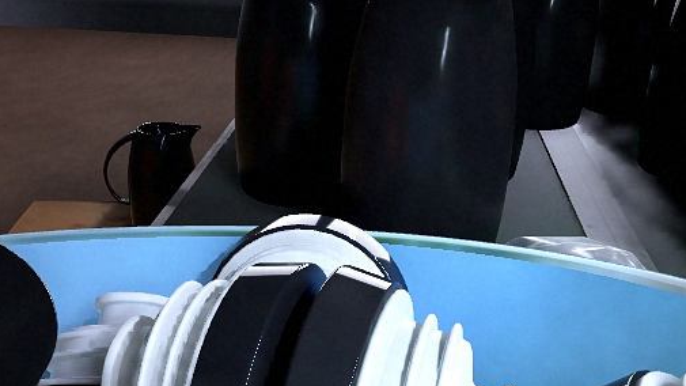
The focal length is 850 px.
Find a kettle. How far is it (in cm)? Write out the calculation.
Location: (169, 144)
Edges: (118, 202), (179, 123)
Size in pixels = sqrt((179 - 118)**2 + (202 - 123)**2) = 100 px
Real size ~ 17.0 cm
Depth = focal length * real size / size in pixels = 850 * 17.0 / 100 = 144.5 cm
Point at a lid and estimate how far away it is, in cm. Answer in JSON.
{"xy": [366, 364], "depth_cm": 19.6}
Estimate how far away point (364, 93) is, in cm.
54.2
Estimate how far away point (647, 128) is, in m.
0.79
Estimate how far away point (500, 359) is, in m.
0.31
